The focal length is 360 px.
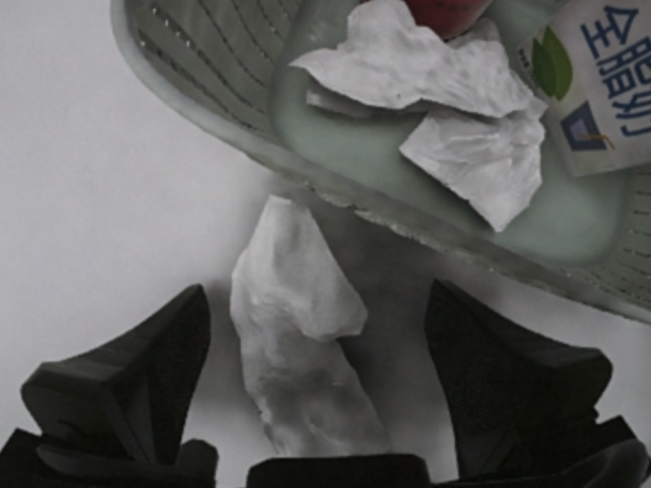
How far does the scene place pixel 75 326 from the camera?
5.26 inches

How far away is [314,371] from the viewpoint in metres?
0.13

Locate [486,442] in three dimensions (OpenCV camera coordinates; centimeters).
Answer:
(4.1, 5.1, 7.6)

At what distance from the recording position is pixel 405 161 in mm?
134

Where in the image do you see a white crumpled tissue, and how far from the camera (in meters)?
(304, 285), 0.105 meters

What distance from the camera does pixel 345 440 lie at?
11.2 cm

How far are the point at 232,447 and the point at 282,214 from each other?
109 mm

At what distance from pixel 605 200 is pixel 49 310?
27.3 centimetres

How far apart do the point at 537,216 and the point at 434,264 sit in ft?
0.17

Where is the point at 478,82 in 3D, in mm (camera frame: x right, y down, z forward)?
(56, -55, 111)

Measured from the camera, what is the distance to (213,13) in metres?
0.07

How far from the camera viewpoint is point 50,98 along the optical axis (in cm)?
12.8

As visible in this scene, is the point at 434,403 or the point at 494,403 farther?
the point at 434,403

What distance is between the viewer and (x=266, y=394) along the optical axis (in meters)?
0.12

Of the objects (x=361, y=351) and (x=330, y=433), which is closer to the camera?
(x=330, y=433)

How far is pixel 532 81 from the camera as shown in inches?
5.19

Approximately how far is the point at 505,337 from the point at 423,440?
0.09 meters
